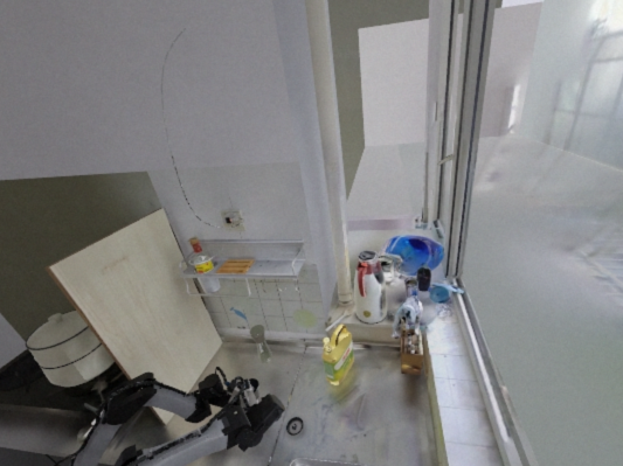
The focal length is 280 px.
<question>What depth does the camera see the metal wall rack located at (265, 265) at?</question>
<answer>110.4 centimeters</answer>
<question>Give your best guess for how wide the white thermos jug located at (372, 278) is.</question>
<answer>13.9 centimeters</answer>
